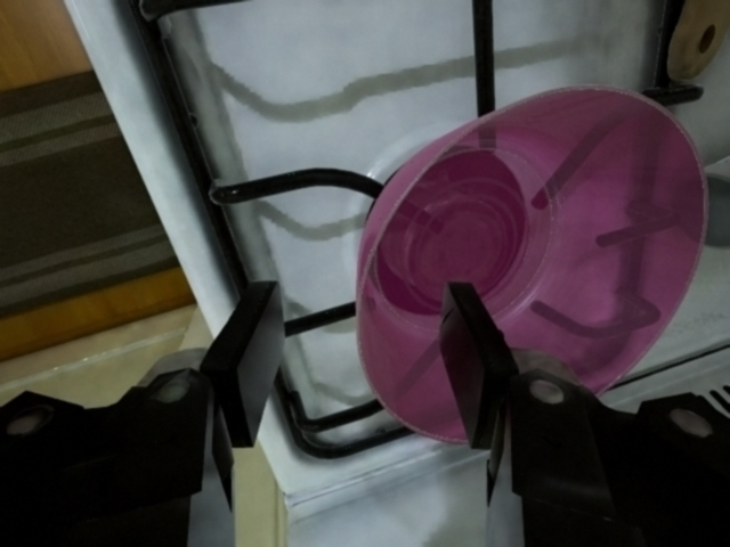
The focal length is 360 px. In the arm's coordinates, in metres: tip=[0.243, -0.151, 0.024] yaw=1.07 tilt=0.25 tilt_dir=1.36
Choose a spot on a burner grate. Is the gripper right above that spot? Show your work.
Burner grate: at (151, 27)
Spot straight below the gripper: (355, 295)
Gap right in the image ~ -0.057 m
Gap up in the image ~ 0.079 m
Image right, in the arm's axes = (cos(yaw), sin(yaw)) = (cos(1.07), sin(1.07)) = (0.480, 0.877)
Image up, in the arm's axes = (-sin(yaw), cos(yaw)) = (-0.877, 0.480)
Move = gap right * image right + gap up * image up = -0.057 * (0.480, 0.877) + 0.079 * (-0.877, 0.480) = (-0.097, -0.012) m
Goal = tip + move = (0.243, -0.151) + (-0.097, -0.012) = (0.146, -0.163) m
Distance to move = sqrt((-0.097)**2 + (-0.012)**2) = 0.098 m
Lined up (within 0.02 m)? 0.098 >= 0.02, so no
